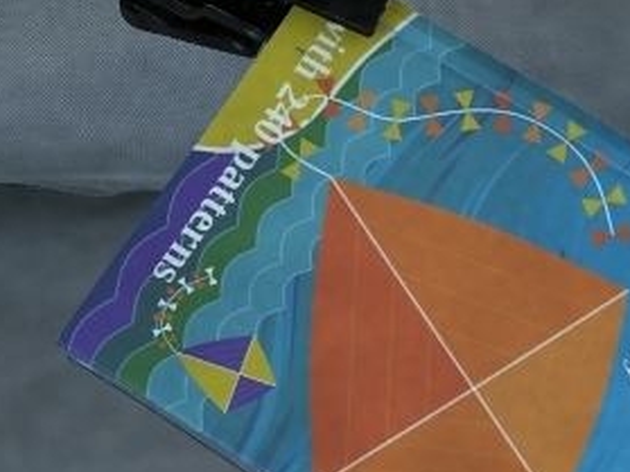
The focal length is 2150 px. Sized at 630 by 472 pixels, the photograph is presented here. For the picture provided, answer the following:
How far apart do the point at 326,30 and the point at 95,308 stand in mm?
121

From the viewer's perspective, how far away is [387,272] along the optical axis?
2.280 ft

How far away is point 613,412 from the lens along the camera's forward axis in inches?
26.94

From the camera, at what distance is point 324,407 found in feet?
2.236

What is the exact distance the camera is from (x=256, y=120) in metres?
0.708

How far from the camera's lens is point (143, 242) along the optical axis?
69.5cm

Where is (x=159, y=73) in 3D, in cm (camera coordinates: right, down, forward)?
(-7.3, -7.6, 100.8)

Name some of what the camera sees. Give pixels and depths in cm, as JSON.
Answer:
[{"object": "book", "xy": [278, 290], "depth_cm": 69.2}]

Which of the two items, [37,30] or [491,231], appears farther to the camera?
[37,30]

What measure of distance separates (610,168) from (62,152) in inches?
15.33

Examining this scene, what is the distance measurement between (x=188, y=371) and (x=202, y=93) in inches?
13.63

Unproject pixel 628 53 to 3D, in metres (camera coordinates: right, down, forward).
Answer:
(0.148, -0.086, 1.014)

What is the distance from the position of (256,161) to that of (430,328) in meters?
0.079

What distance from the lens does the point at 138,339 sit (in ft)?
2.247

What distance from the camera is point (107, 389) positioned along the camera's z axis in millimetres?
1035

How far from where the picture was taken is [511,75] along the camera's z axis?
2.347 ft

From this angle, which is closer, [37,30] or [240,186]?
[240,186]
